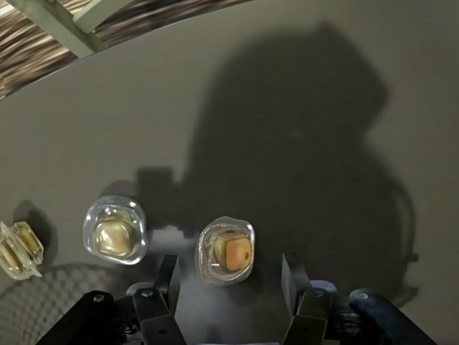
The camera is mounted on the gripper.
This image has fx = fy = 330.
left or right to line up w/ the packaged snack @ 112,233?
left
To get the tool pointing straight at the point at 408,311, which way do I go and by how much? Answer in centimetres.
right: 14.7, down: 7.1
The point at 181,307 on the left side of the tool?
Yes.
Give the along-axis distance from the fingertip plane to the packaged snack @ 112,233. Answer in centimetres.
1.3
How far forward of the tool tip is the point at 181,307, along the tool axis? Answer in centimetres.
3.4
